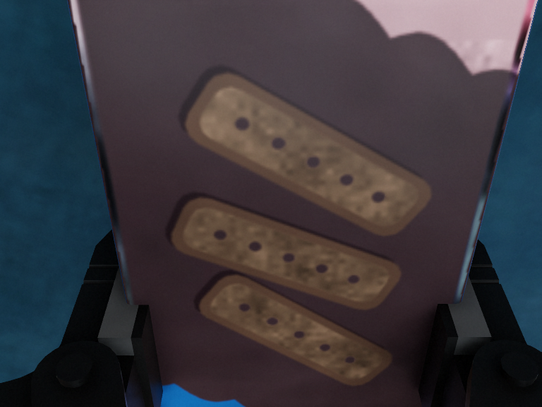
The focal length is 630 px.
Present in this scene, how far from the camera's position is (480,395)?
0.278 feet

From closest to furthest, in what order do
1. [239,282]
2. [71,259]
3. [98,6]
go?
[98,6] → [239,282] → [71,259]

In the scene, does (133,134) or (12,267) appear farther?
(12,267)

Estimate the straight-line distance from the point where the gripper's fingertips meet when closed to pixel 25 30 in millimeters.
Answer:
131

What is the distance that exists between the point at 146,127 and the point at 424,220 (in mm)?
41

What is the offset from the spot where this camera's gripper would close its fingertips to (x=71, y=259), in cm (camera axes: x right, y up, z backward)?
(-8.7, -1.4, -13.6)

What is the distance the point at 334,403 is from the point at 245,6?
0.07 m

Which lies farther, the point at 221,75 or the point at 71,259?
the point at 71,259

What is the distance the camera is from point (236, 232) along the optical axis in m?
0.09

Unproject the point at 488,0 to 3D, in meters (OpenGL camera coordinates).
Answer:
(0.025, 0.023, -0.071)

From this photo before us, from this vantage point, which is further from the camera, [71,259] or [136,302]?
[71,259]

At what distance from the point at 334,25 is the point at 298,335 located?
0.174 feet

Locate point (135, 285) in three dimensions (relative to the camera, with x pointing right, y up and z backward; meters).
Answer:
(-0.021, -0.013, -0.097)

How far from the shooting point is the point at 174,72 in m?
0.08

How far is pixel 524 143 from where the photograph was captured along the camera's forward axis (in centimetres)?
23.0

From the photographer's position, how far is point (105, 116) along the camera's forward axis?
79 mm

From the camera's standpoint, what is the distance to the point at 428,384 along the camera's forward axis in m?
0.11

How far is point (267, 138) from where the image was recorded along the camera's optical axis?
0.267ft

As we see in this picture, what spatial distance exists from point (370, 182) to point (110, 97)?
36 mm

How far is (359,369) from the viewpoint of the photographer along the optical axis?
0.11 metres

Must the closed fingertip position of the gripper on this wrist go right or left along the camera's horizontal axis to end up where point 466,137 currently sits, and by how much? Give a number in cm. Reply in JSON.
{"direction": "right", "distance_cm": 2.2}

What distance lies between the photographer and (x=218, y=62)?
7.5 centimetres

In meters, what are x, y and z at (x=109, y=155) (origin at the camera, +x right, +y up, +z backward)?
(-0.021, 0.006, -0.083)

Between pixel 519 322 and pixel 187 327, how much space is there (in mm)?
226

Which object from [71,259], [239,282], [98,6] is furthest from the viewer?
[71,259]

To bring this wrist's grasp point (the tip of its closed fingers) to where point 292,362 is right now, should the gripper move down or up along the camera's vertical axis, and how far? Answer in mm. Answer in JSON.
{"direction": "down", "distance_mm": 18}
